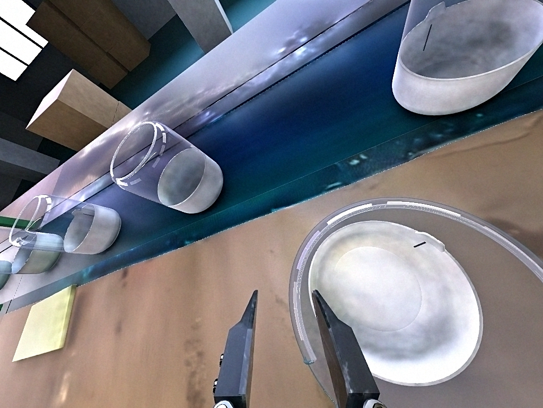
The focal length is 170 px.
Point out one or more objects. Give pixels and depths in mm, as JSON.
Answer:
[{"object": "clear jar", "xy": [93, 227], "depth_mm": 548}]

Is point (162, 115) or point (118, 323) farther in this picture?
point (162, 115)

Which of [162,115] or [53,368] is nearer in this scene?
[53,368]

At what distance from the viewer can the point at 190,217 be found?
500 mm

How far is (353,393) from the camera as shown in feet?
0.223

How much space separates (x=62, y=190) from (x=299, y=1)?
1.488m

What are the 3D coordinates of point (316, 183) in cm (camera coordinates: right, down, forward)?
(9.6, -4.5, 37.2)

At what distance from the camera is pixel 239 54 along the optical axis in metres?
0.677

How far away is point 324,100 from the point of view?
44.1 centimetres

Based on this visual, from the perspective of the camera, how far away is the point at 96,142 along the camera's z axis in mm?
1012

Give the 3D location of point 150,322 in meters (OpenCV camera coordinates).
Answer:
(-0.296, 0.290, 0.424)

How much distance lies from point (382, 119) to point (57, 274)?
1248 millimetres

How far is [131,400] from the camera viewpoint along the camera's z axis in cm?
37.6

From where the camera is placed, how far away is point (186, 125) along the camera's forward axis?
0.667 metres

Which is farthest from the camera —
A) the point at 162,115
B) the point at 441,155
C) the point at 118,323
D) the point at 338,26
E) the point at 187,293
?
the point at 162,115

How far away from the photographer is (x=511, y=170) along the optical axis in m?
0.250

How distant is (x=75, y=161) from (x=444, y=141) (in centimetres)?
167.7

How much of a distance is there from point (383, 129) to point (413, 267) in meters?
0.266
